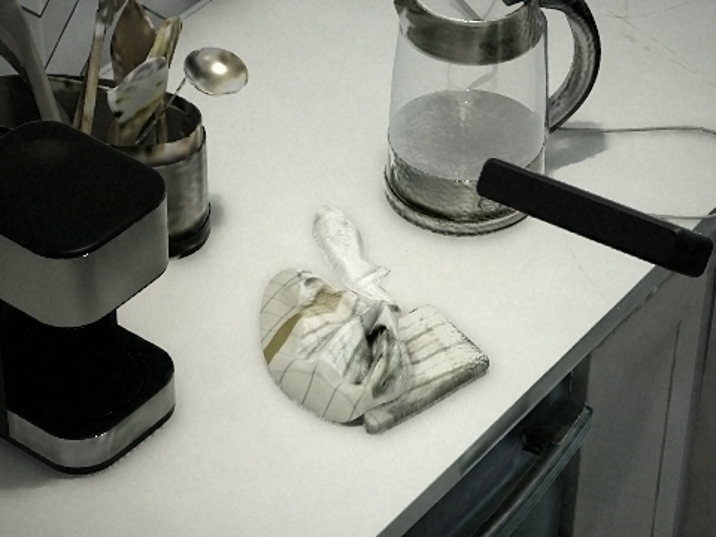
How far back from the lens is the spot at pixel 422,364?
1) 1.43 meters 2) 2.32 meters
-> 2
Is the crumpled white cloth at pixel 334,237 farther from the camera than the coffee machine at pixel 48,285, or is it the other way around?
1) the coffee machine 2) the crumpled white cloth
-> 2
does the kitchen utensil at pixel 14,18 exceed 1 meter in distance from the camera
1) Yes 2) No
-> 1
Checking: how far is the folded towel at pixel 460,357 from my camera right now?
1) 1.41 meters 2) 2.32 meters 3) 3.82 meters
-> 2
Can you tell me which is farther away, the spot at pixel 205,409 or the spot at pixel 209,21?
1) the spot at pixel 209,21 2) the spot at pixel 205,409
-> 1
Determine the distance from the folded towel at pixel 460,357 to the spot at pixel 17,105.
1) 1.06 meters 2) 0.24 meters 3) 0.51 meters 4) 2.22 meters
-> 3
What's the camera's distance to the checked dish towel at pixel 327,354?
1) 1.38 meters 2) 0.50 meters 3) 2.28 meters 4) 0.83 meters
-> 3
